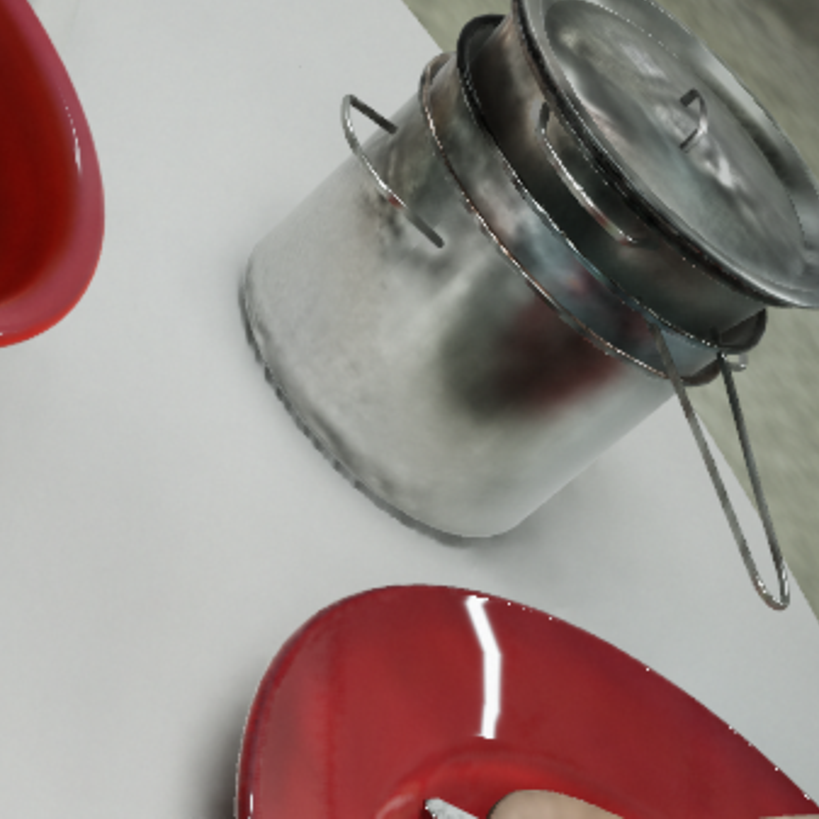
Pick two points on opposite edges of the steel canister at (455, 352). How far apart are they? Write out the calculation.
True span: about 8.8 cm
Endpoints: (335, 170), (551, 498)
Apparent span = sqrt((551 - 335)^2 + (498 - 170)^2) = 393 px
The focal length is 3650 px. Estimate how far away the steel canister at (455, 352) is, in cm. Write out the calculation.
Depth = focal length * true span / apparent span = 3650 * 8.8 / 393 = 81.7 cm
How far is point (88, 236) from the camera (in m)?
0.662
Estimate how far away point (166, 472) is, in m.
0.760
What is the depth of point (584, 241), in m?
0.776
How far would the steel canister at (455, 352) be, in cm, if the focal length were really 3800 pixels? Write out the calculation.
Depth = focal length * true span / apparent span = 3800 * 8.8 / 393 = 85.1 cm
